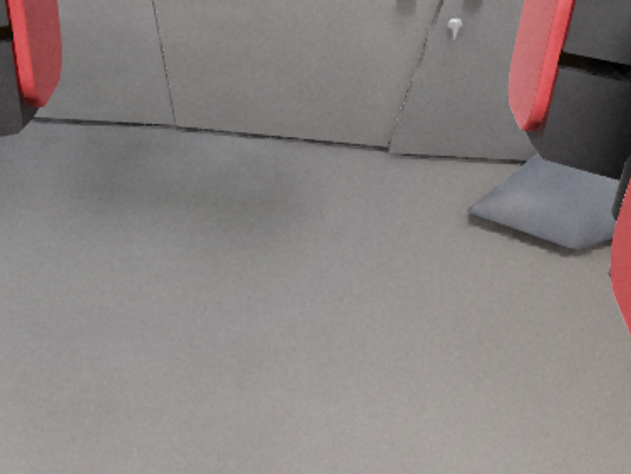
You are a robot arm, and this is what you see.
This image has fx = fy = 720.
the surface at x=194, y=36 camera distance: 110 cm.
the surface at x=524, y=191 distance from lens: 127 cm.
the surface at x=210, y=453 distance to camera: 115 cm.
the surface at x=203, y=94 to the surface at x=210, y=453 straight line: 61 cm.
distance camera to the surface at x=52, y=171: 132 cm.
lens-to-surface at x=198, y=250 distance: 128 cm.
